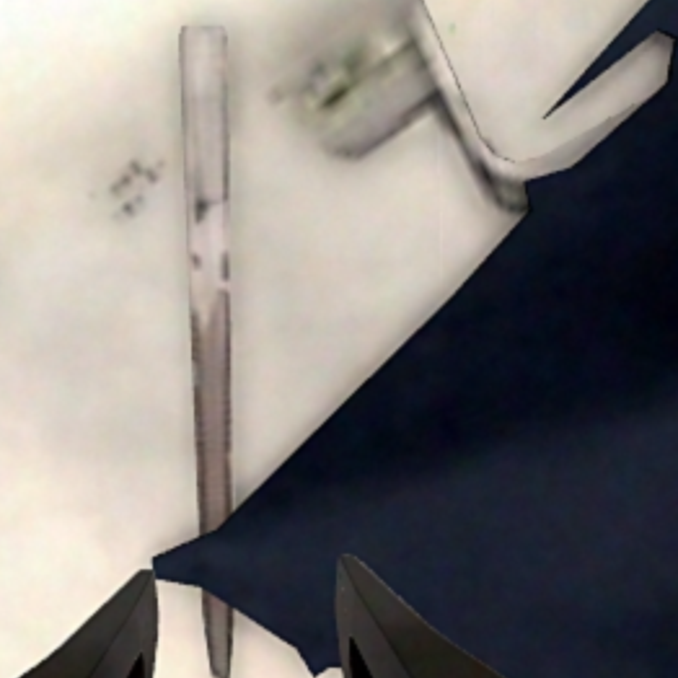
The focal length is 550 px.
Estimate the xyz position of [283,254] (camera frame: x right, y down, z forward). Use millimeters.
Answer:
(-20, -21, 151)

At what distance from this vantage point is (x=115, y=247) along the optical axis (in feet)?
0.465

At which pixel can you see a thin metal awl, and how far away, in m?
(205, 291), 0.147 m

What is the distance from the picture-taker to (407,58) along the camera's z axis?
0.144m

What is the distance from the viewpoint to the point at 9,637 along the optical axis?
0.169 meters

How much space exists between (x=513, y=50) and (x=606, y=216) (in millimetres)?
47

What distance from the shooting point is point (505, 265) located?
157mm

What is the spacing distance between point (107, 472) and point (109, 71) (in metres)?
0.112

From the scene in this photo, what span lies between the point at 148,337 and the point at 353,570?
0.294ft

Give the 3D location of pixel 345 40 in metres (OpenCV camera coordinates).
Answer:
(-0.003, -0.070, 0.140)

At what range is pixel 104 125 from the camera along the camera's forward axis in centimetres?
13.4

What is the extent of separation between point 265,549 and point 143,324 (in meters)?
0.079

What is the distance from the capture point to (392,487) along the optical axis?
0.539 feet

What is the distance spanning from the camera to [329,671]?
195mm

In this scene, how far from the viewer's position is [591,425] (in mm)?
165
